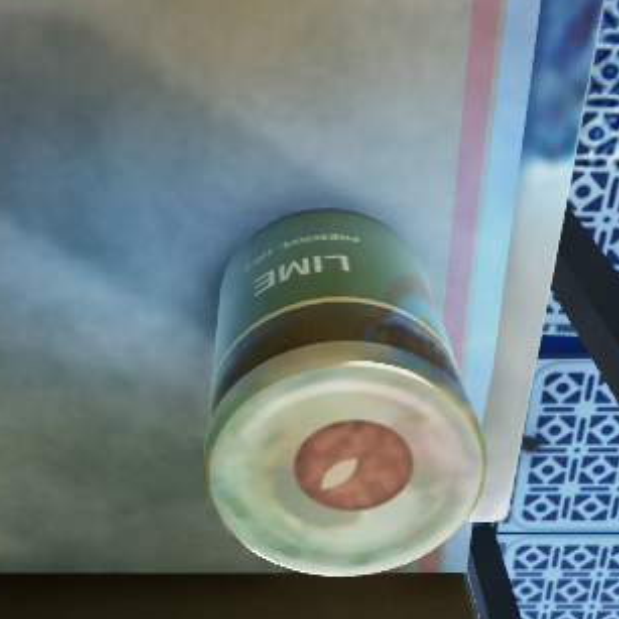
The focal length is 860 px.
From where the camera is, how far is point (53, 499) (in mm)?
232

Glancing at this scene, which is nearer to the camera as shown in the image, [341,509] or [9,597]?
[341,509]

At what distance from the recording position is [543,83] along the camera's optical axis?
18.0 centimetres

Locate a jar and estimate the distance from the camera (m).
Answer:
(347, 470), 0.149 m

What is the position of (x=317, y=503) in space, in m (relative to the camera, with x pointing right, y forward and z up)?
(0.001, 0.152, -0.034)

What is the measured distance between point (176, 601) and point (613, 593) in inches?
50.60

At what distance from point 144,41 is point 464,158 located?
0.072m

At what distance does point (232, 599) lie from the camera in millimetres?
247

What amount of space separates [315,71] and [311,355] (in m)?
0.068

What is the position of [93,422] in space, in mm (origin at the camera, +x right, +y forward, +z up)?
(-56, 220, -29)

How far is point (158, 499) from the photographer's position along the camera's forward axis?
23.4 centimetres

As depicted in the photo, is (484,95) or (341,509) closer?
(341,509)

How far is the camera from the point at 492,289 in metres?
0.205

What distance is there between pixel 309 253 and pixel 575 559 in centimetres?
129.0

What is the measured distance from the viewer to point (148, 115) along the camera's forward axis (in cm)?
17.9

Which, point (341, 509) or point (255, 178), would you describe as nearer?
point (341, 509)

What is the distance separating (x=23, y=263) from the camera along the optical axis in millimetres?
195

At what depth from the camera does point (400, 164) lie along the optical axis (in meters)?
0.188
